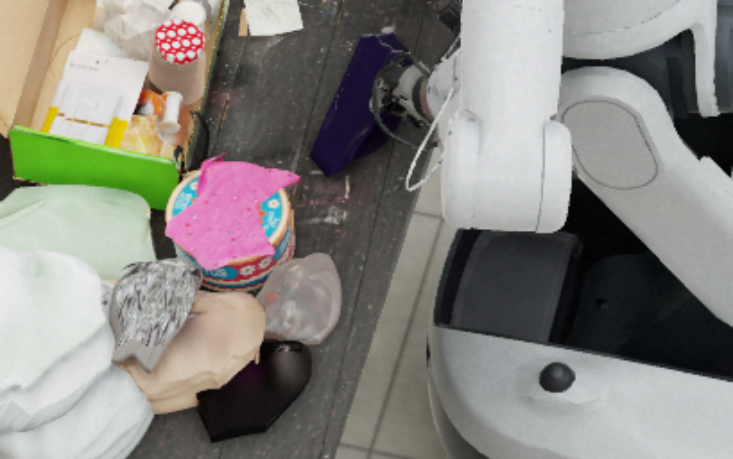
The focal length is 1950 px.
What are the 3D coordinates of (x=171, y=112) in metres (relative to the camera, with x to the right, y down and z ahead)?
(-0.230, -0.138, 2.292)

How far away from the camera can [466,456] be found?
265.8cm

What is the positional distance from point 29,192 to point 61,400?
300 millimetres

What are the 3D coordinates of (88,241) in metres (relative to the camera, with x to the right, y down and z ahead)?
(-0.308, 0.013, 2.150)

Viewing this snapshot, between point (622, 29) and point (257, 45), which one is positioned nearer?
point (622, 29)

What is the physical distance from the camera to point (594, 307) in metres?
2.765

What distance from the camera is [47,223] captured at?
7.090 ft

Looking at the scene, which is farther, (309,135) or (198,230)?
(309,135)

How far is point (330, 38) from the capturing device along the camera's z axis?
2.418 m

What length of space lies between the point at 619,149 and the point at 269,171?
414 mm

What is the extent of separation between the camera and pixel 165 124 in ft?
7.494

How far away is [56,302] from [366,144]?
464 mm

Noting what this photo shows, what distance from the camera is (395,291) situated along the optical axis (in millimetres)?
3089

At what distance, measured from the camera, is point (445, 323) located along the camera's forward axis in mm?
2746

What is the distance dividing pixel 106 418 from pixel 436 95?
1.619 ft

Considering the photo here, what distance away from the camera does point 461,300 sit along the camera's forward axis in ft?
9.190

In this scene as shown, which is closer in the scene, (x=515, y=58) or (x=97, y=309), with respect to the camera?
(x=515, y=58)
